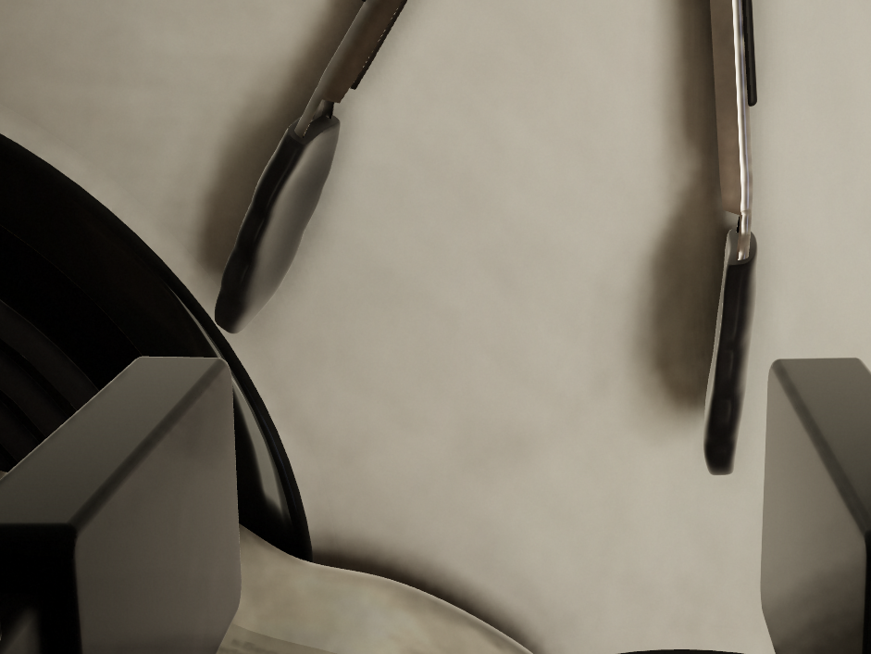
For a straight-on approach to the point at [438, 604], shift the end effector twenty-three millimetres to the left and ninety-eight millimetres down.
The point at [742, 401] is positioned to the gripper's right.
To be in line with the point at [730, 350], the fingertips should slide thirty-seven millimetres to the right.
